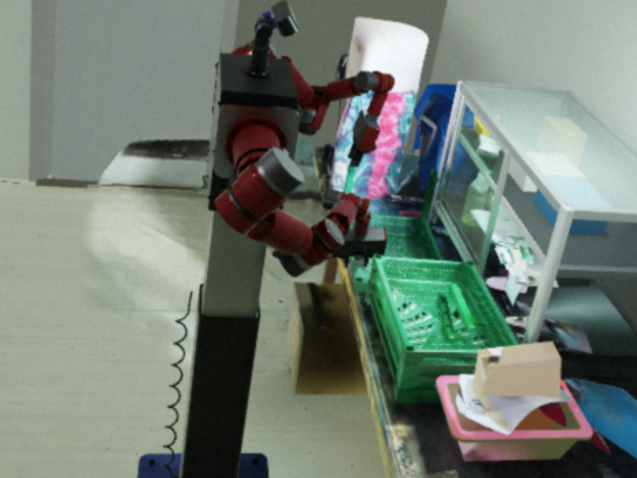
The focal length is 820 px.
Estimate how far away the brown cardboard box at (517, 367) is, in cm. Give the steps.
True span ≈ 19.6 cm
Opposite edges: (475, 366), (560, 370)
Apparent span = √((560 − 475)² + (370 − 366)²) = 85 px
Distance = focal length × true span ÷ apparent span = 820 × 19.6 ÷ 85 = 189.1 cm
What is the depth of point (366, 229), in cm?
224.7
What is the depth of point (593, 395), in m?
1.955
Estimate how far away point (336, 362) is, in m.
3.104
